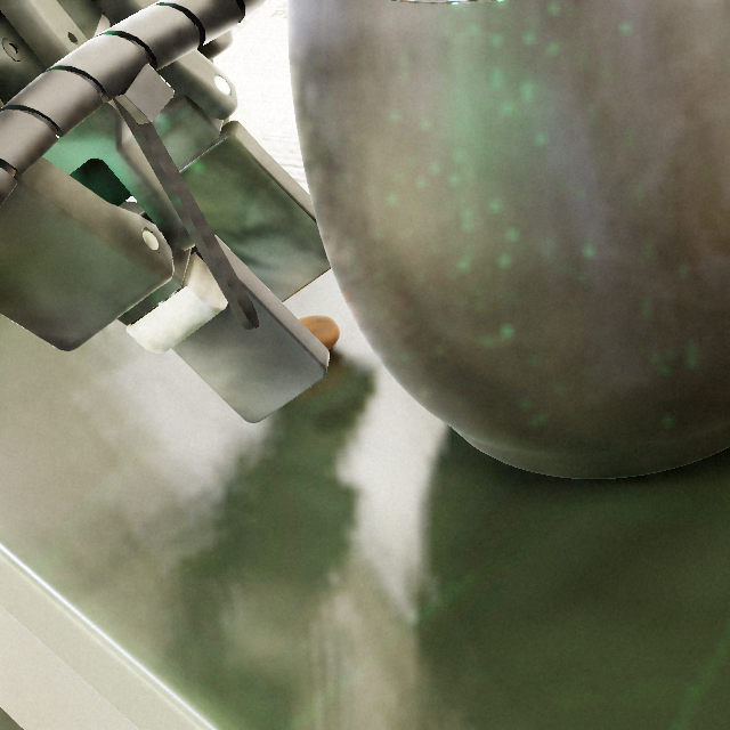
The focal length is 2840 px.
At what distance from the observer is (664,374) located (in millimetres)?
503

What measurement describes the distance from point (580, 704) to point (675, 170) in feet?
0.304

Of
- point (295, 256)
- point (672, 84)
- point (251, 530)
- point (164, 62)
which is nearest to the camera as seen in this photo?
point (672, 84)

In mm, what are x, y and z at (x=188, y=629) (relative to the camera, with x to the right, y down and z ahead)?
(-33, 49, 527)

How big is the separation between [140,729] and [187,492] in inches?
2.02

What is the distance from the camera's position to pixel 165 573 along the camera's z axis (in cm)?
54.3

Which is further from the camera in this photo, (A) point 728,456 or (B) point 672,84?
(A) point 728,456

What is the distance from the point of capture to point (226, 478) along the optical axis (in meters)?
0.565

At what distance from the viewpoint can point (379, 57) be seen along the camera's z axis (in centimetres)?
48.4

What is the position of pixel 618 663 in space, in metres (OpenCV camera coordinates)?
(0.044, 0.052, 0.493)

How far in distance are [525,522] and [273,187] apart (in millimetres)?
98

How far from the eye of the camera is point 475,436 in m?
0.532

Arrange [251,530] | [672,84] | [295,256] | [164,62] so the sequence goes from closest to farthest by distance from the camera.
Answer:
[672,84] < [164,62] < [251,530] < [295,256]

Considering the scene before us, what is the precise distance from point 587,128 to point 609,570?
0.285ft

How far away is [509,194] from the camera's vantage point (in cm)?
48.3

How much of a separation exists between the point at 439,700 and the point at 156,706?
0.190 feet

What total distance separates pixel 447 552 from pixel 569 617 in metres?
0.033

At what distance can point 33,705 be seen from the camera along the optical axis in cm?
67.7

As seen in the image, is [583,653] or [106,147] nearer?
[583,653]

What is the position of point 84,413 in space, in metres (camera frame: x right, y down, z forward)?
(-0.059, 0.010, 0.595)

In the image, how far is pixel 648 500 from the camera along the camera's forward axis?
53.0cm

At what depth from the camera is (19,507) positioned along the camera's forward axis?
572 millimetres

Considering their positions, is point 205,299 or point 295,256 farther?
point 295,256
